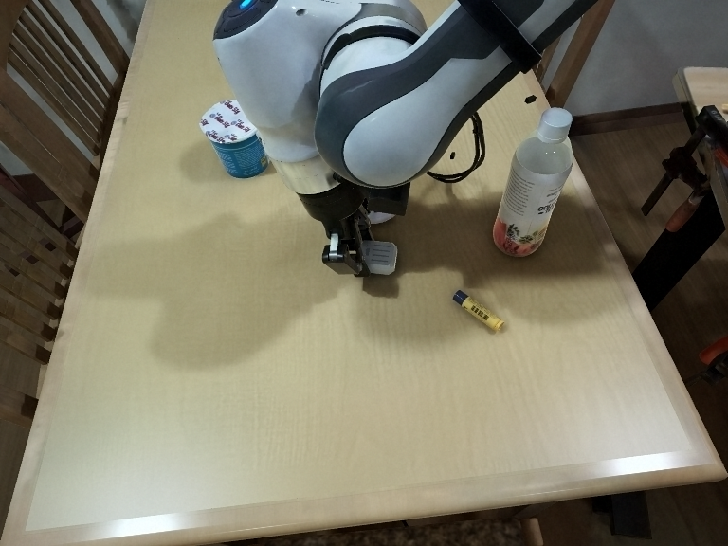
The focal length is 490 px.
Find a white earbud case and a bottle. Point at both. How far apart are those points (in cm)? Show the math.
White earbud case: at (386, 252), depth ≈ 65.0 cm
Bottle: at (549, 172), depth ≈ 52.9 cm
Difference across the image ≈ 18.9 cm
Depth difference = 65.0 - 52.9 = 12.1 cm
Distance = √(difference across the image² + depth difference²) = √(18.9² + 12.1²) = 22.4 cm
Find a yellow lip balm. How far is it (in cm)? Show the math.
Location: (482, 316)
Opposite edges: (464, 300), (501, 327)
Span in the image = √((501 - 464)² + (327 - 300)²) = 46 px
True span ≈ 5.4 cm
Distance = focal length · true span / span in the image = 490 · 5.4 / 46 = 57.5 cm
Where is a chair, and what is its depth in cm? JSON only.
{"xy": [114, 55], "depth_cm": 128.0}
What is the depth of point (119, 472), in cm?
53.5
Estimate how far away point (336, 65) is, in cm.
36.6
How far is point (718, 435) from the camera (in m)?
1.247
